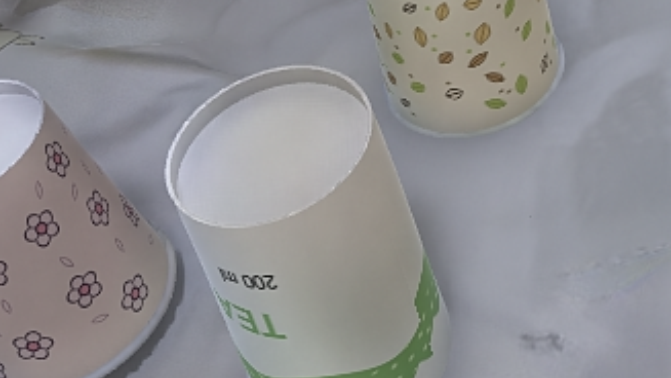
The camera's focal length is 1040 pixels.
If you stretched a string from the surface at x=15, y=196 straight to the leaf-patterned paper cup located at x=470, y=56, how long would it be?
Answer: Approx. 13.8 cm
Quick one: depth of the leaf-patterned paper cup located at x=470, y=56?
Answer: Approx. 31.3 cm
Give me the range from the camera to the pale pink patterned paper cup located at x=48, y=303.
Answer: Approx. 29.2 cm
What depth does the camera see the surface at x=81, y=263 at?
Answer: Approx. 29.4 cm
